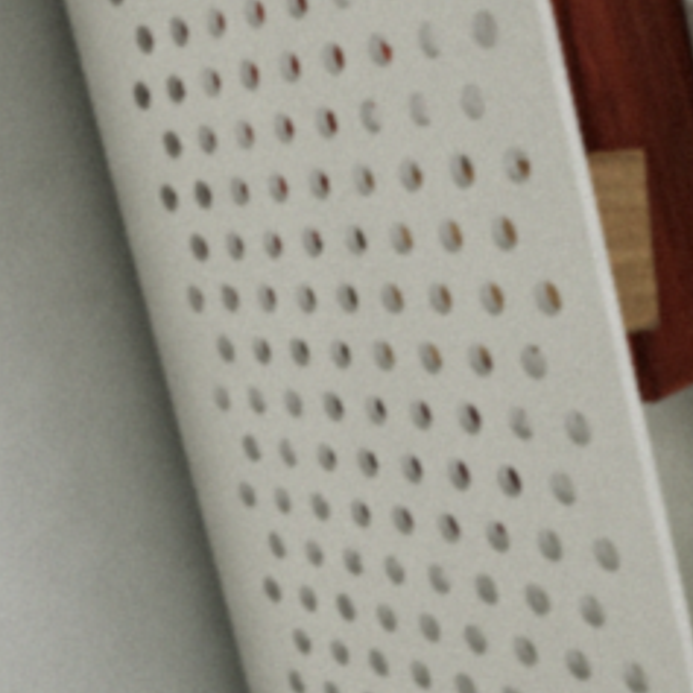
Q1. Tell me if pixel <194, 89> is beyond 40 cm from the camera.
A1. no

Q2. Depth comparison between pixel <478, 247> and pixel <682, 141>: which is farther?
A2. pixel <682, 141>

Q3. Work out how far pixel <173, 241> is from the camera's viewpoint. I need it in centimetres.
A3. 25.0 cm

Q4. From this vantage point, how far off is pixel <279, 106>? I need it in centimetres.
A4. 21.9 cm

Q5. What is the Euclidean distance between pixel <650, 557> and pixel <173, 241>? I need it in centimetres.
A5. 9.2 cm

